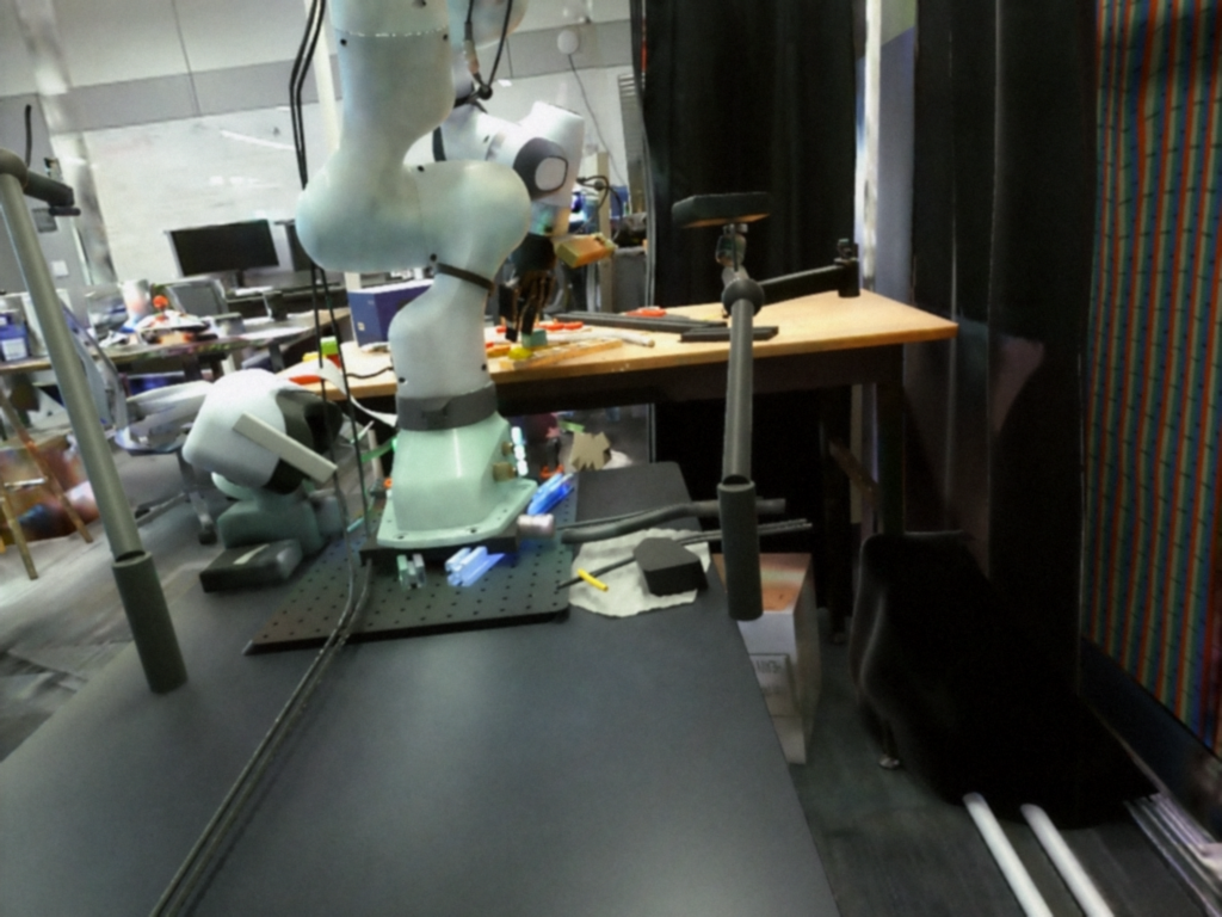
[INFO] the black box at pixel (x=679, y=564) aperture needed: 59 millimeters
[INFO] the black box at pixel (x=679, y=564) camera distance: 784 millimeters
